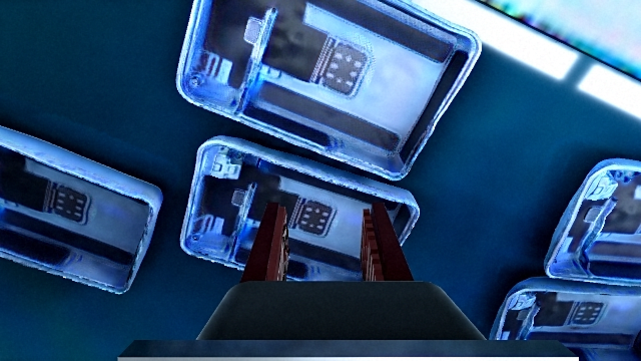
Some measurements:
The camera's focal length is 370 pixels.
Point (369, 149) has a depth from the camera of 166 millimetres.
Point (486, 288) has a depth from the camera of 214 millimetres.
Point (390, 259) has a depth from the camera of 96 millimetres.
